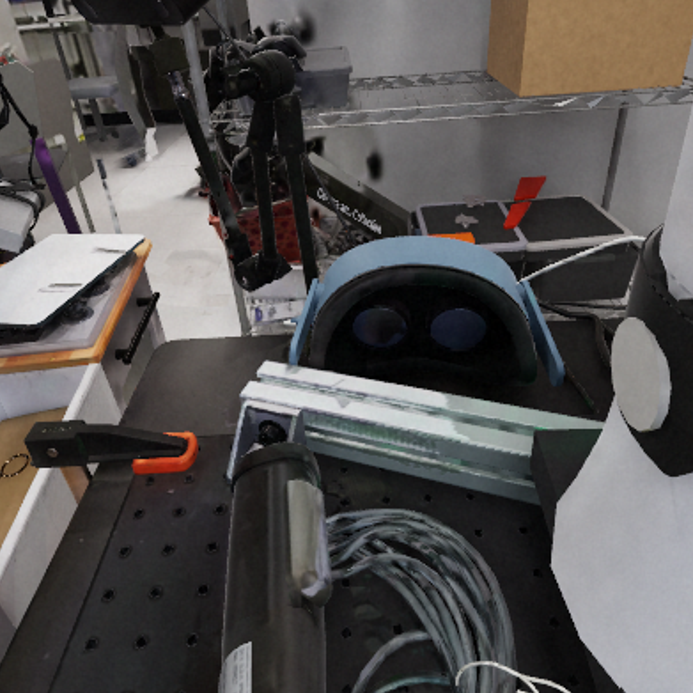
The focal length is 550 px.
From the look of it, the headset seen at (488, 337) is 427 millimeters from the camera.
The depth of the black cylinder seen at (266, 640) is 228 millimeters.
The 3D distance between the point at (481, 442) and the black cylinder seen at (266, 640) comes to 158 millimeters.
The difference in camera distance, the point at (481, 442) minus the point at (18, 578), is -234 millimeters.
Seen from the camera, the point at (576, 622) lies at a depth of 220 millimeters.
